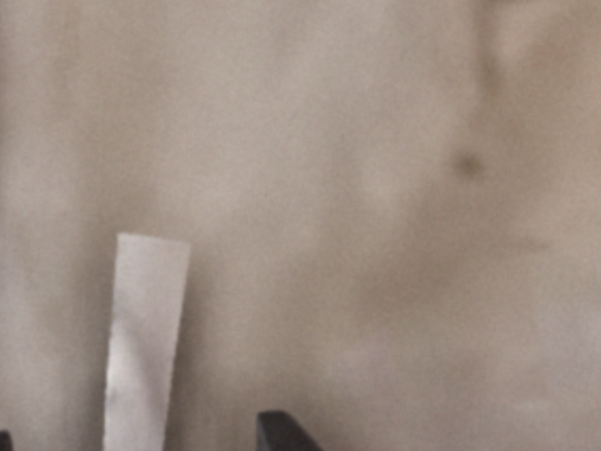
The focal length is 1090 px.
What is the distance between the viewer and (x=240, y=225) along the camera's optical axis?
120 mm

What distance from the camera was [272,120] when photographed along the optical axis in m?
0.119

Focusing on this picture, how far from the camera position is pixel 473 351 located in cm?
12.6

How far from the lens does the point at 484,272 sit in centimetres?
12.5

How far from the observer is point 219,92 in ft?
0.388

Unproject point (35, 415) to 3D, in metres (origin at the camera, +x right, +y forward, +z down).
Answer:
(-0.030, 0.119, 0.021)

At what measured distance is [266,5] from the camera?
0.118 metres

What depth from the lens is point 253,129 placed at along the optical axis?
11.9 cm

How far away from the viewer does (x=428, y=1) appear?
0.121 metres

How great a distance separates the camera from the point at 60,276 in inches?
4.64
